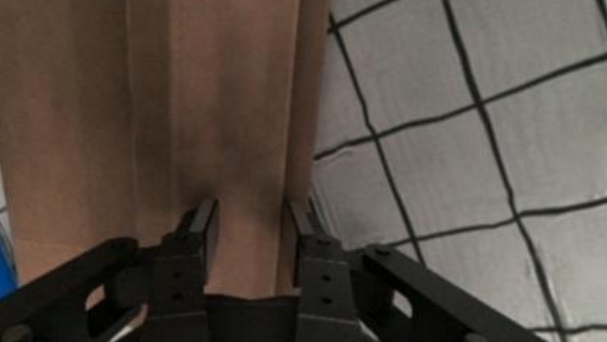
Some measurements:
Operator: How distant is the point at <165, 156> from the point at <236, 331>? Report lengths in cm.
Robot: 9.2
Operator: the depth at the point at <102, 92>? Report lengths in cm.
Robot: 17.7
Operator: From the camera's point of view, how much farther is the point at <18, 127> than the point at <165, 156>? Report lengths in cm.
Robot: 4.6
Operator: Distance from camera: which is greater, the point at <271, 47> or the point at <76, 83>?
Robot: point at <76, 83>
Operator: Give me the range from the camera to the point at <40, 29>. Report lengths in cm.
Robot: 17.2
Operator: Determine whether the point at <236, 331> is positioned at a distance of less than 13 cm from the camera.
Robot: yes
